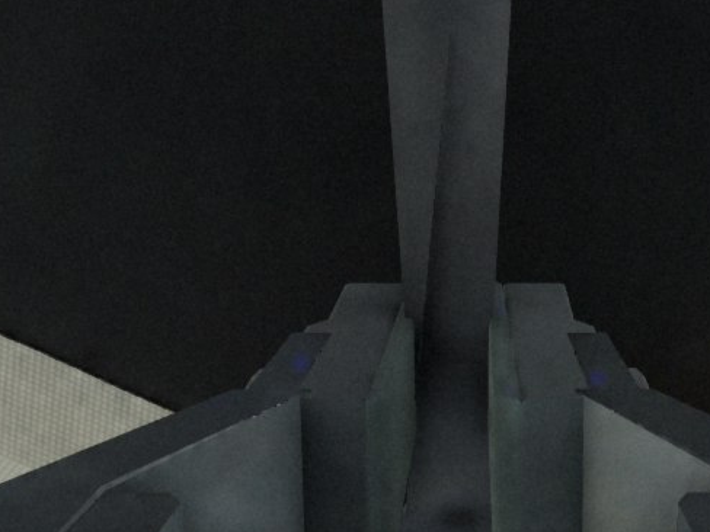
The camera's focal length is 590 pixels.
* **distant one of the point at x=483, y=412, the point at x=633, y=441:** The point at x=483, y=412.
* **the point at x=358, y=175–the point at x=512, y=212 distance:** 56 mm.
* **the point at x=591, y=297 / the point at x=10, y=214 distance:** 209 mm.
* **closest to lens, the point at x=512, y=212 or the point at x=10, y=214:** The point at x=512, y=212.
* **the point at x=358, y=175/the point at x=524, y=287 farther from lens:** The point at x=358, y=175.
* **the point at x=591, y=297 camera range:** 205 mm.
